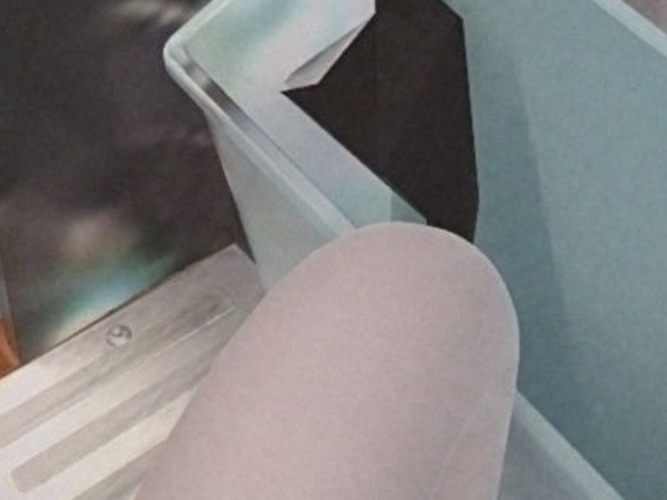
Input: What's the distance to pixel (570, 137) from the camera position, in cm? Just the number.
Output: 24.6
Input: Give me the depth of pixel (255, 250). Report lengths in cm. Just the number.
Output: 29.0
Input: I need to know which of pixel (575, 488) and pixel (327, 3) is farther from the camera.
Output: pixel (327, 3)
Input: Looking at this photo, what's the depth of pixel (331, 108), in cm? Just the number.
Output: 24.9
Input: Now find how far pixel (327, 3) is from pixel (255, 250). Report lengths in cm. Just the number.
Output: 6.0
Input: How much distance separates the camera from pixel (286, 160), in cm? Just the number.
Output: 22.8
